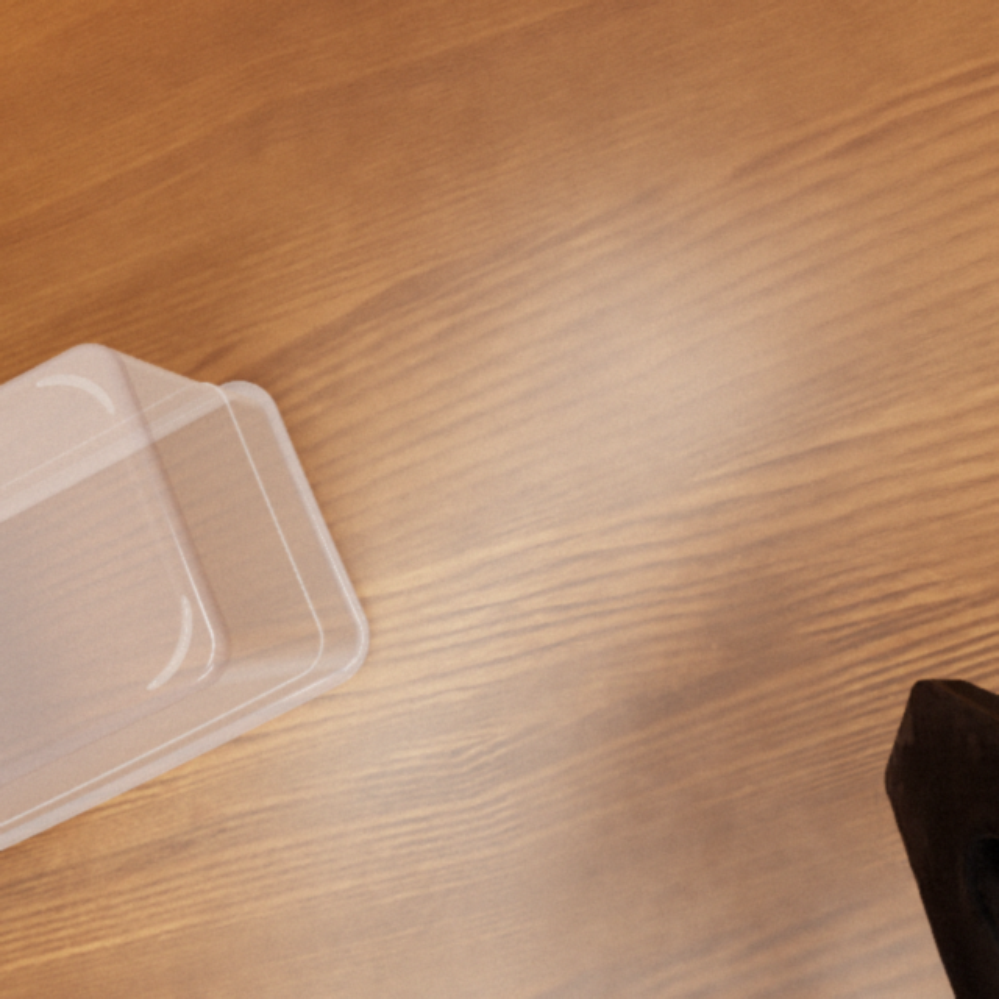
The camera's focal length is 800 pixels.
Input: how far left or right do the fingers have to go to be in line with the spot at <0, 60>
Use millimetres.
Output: 232 millimetres left
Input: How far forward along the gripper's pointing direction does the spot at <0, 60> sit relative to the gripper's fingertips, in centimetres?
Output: about 37.2 centimetres
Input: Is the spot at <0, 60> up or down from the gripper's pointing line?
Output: up
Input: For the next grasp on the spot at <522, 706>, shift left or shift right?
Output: right
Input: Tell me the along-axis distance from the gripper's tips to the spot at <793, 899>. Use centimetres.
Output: about 13.6 centimetres
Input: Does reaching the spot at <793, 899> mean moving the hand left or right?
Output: right
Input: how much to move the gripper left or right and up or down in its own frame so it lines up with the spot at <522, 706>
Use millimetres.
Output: 15 millimetres right; 149 millimetres down
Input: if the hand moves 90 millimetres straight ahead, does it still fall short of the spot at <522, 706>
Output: yes
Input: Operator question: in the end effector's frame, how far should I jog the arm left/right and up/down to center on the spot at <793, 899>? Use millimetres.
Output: 112 millimetres right; 198 millimetres down
